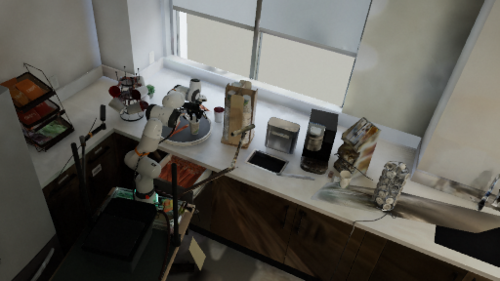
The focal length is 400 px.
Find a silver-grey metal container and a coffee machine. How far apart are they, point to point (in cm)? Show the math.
Silver-grey metal container: pixel (277, 128), depth: about 297.0 cm
Coffee machine: pixel (316, 145), depth: about 278.4 cm
Offset in the image plane: about 28.7 cm
Depth offset = 297.0 - 278.4 = 18.6 cm
Straight-line distance = sqrt(offset in the image plane^2 + depth offset^2) = sqrt(28.7^2 + 18.6^2) = 34.2 cm
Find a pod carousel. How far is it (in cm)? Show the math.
Position in the image: (383, 185)
Edge pixels: (379, 180), (402, 190)
Apparent span = sqrt((402 - 379)^2 + (190 - 180)^2) = 25 px
Actual span: about 15.3 cm
Distance = focal length * actual span / apparent span = 400 * 15.3 / 25 = 244.8 cm
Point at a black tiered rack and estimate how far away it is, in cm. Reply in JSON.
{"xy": [48, 142], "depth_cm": 287.7}
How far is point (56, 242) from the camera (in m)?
2.538
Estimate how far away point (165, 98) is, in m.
2.498
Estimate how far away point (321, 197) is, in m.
2.736
